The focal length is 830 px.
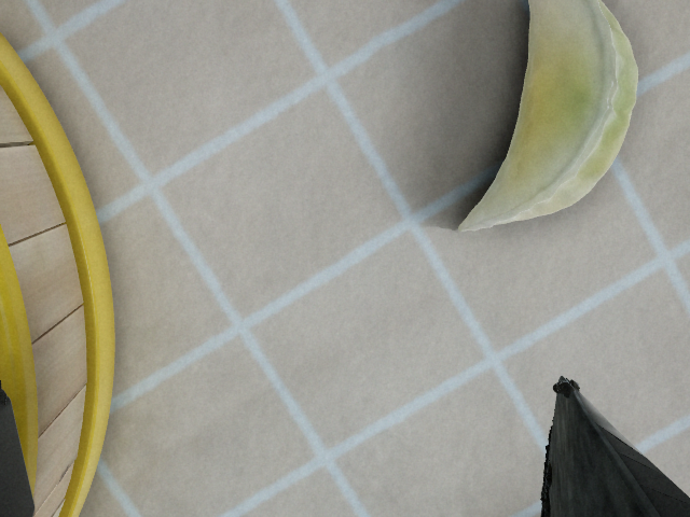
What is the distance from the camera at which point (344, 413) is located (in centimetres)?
20.2

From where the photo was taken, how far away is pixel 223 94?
19.0 cm

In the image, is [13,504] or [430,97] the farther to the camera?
[430,97]

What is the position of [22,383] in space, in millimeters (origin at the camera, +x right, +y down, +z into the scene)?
(-54, 21, 139)

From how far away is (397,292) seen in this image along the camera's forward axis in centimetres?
19.8

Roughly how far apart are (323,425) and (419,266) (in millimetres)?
46

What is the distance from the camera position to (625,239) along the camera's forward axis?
7.79 inches

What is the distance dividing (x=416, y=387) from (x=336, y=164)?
0.188 ft

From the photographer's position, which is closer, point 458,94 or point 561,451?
point 561,451

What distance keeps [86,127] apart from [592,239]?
12.1 cm

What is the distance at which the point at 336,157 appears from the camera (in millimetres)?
193

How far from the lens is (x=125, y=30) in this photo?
0.612 feet

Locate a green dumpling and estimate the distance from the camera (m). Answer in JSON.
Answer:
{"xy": [582, 135], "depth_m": 0.165}

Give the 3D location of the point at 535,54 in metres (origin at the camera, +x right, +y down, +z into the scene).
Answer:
(0.042, -0.045, 0.182)

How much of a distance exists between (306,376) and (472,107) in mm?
75

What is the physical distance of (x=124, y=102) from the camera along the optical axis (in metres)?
0.189

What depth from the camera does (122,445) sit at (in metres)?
0.201
